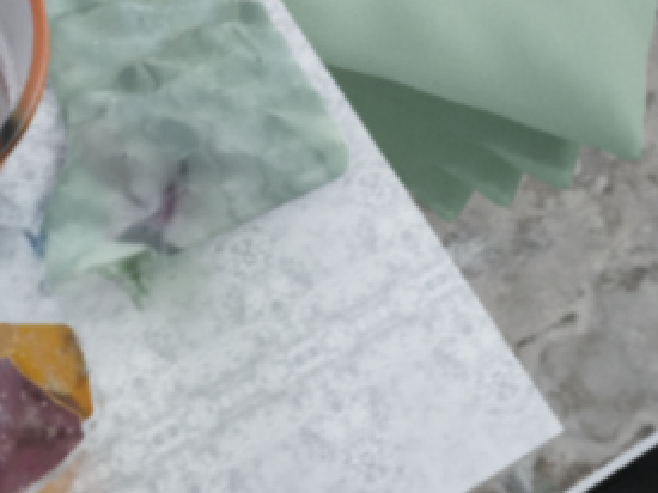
Which is closer to where the photo was taken from, the maroon sheet at (20, 429) or point (230, 89)?
Answer: the maroon sheet at (20, 429)
Which is closer to where the photo was taken from, point (10, 128) or point (326, 118)?
Answer: point (10, 128)
Report the depth value at the pale green cloth at (168, 113).
Answer: 25.8 inches
depth of point (68, 108)
Answer: 25.5 inches
Compute the depth of point (278, 41) in camera coordinates.
Answer: 28.3 inches
